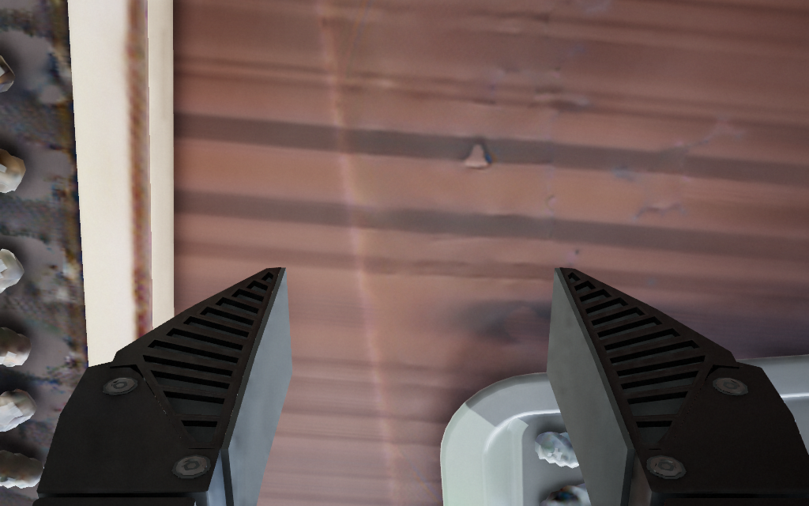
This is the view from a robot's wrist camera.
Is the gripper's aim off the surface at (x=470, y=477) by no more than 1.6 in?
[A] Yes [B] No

[B]

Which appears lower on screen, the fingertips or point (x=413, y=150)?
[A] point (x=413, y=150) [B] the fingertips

[B]

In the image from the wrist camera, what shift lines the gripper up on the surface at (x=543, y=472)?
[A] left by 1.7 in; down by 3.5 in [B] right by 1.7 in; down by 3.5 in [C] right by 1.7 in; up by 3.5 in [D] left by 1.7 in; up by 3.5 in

[B]

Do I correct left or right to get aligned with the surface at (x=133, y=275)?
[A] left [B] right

[A]

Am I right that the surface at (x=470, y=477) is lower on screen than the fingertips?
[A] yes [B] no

[A]

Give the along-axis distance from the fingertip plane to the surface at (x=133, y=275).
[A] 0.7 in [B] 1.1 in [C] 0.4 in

[B]

